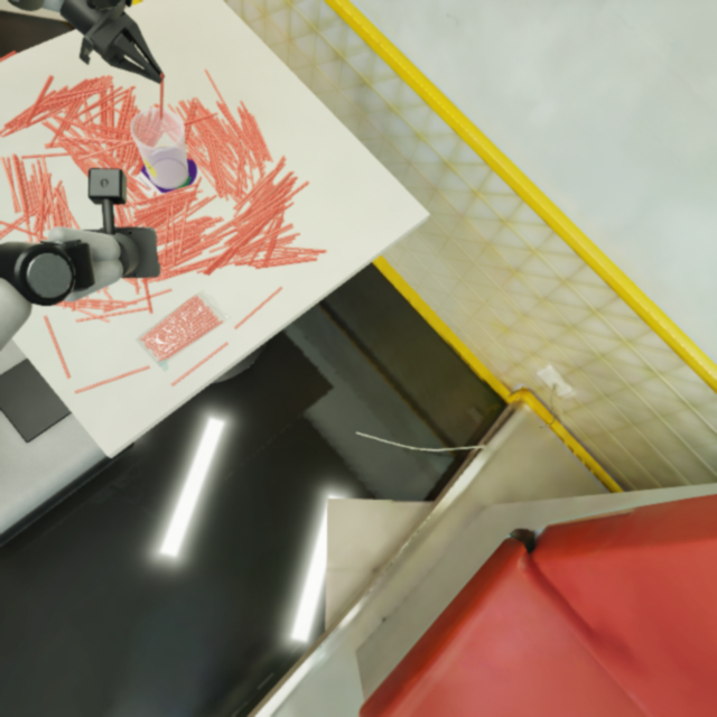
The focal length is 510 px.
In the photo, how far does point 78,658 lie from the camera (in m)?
1.37

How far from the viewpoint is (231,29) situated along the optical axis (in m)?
1.17

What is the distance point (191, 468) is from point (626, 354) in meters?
1.29

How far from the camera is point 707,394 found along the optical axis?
1.19 m

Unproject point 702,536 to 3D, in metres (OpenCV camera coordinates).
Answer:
(0.494, 0.255, 0.725)

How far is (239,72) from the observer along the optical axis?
3.732 feet

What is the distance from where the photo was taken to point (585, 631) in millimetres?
1035

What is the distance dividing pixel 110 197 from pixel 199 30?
74.2 cm

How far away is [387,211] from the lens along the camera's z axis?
43.17 inches

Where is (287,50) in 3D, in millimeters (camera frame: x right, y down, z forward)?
(-222, -959, 1574)

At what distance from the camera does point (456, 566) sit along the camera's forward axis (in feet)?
4.46

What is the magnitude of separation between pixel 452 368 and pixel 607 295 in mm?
696

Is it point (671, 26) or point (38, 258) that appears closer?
point (38, 258)

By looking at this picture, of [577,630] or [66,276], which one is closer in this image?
[66,276]

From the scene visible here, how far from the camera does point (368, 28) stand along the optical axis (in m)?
1.25

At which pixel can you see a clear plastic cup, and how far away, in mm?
(156, 154), 907 mm

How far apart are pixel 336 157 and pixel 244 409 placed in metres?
0.88

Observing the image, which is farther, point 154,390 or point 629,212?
point 629,212
